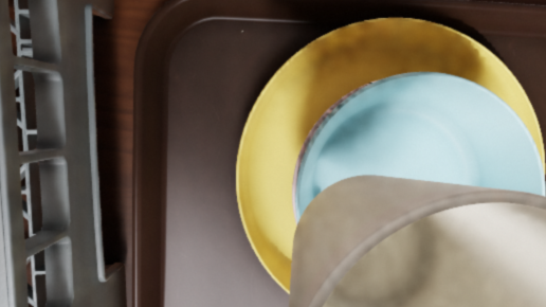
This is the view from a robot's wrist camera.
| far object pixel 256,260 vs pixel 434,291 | Pixel 256,260 |
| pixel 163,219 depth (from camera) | 0.248 m |
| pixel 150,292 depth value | 0.245 m |
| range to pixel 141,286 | 0.238 m |
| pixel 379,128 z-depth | 0.220 m |
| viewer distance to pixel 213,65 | 0.240 m |
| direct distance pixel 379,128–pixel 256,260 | 0.115 m |
